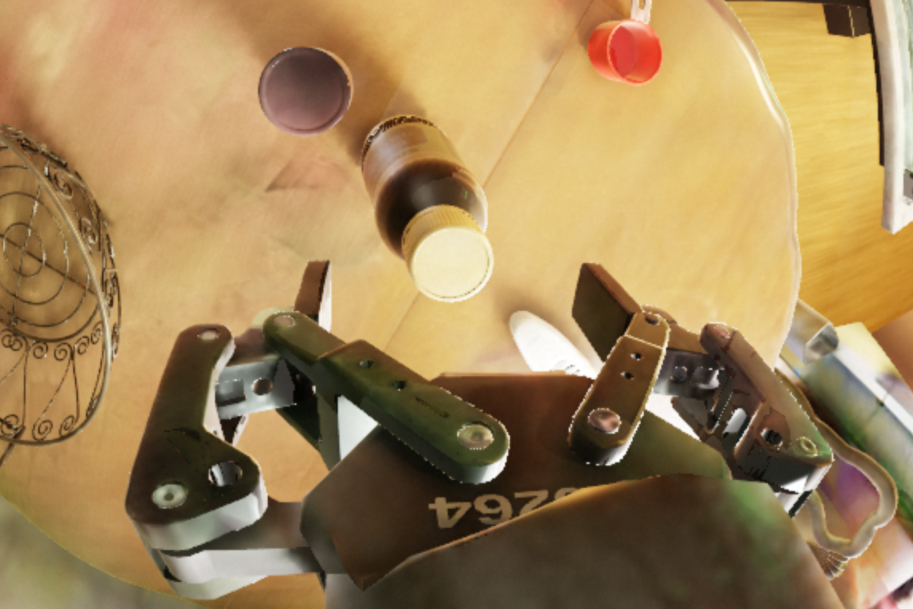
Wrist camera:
The straight-line distance between the gripper tips and the red measuring cup seen at <628, 61> is 30 cm.
Between the surface at <35, 233> and the surface at <362, 90>, the end-of-arm tool is nearest to the surface at <362, 90>.
For the fingers to line up with the surface at <295, 228>, the hand should shift 9 cm left.
The fingertips would draw even with the surface at <295, 228> after a forward move of 22 cm.
